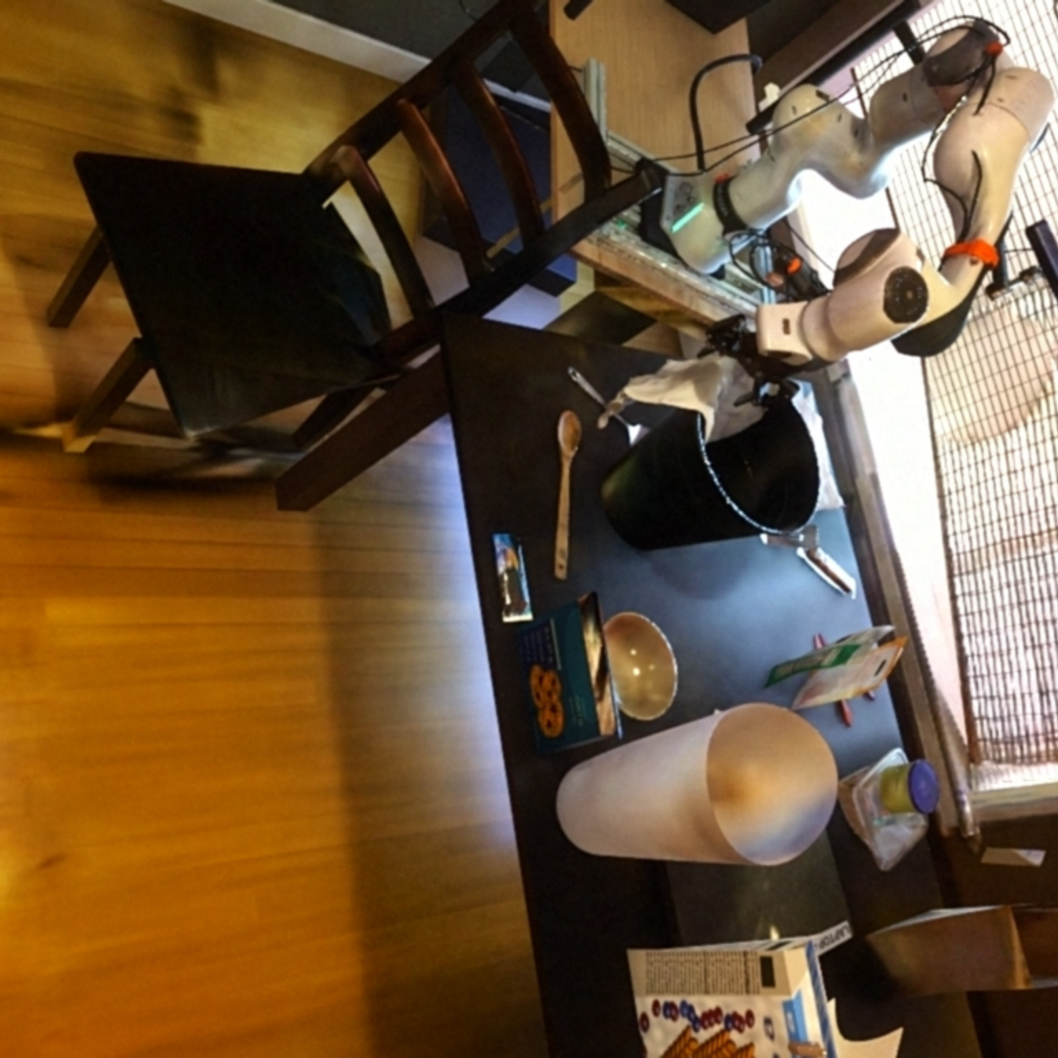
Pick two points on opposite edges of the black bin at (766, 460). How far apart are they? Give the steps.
Physical span ≈ 34.5 cm
Edges: (602, 485), (818, 461)
Span in pixels = √((818 - 602)² + (485 - 461)²) = 217 px
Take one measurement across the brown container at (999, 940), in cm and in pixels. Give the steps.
Physical span ≈ 12.2 cm
Edges: (997, 906), (1004, 988)
Span in pixels = √((1004 - 997)² + (988 - 906)²) = 82 px
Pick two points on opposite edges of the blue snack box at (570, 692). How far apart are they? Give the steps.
Physical span ≈ 19.1 cm
Edges: (557, 609), (579, 745)
Span in pixels = √((579 - 557)² + (745 - 609)²) = 138 px
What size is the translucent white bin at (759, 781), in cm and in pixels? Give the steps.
Physical span ≈ 36.4 cm
Edges: (569, 772), (837, 789)
Span in pixels = √((837 - 569)² + (789 - 772)²) = 269 px
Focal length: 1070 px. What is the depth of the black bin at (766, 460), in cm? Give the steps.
Distance = focal length × physical span / span in pixels = 1070 × 34.5 / 217 = 170.1 cm
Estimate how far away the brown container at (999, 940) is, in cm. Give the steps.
Distance = focal length × physical span / span in pixels = 1070 × 12.2 / 82 = 159.2 cm
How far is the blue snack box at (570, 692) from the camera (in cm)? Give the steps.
Distance = focal length × physical span / span in pixels = 1070 × 19.1 / 138 = 148.1 cm
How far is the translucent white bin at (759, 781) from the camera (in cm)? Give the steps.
Distance = focal length × physical span / span in pixels = 1070 × 36.4 / 269 = 144.8 cm
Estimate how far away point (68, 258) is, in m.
2.19
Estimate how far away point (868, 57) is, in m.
2.84
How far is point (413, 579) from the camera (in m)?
2.44
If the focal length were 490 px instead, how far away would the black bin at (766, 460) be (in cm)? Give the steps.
Distance = focal length × physical span / span in pixels = 490 × 34.5 / 217 = 77.9 cm
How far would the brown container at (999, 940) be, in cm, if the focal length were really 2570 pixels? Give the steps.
Distance = focal length × physical span / span in pixels = 2570 × 12.2 / 82 = 382.4 cm
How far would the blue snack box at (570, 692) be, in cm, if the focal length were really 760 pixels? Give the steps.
Distance = focal length × physical span / span in pixels = 760 × 19.1 / 138 = 105.2 cm
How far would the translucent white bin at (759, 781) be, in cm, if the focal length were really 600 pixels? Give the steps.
Distance = focal length × physical span / span in pixels = 600 × 36.4 / 269 = 81.2 cm
